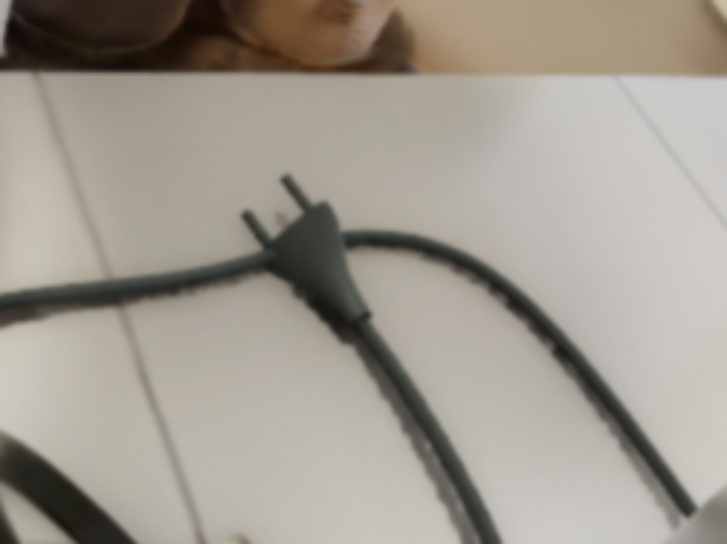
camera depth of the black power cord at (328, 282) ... 33.4 centimeters.
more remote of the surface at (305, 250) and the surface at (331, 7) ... The surface at (331, 7).
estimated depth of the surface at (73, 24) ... 37.1 centimeters.
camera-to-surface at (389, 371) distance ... 32.4 centimeters.
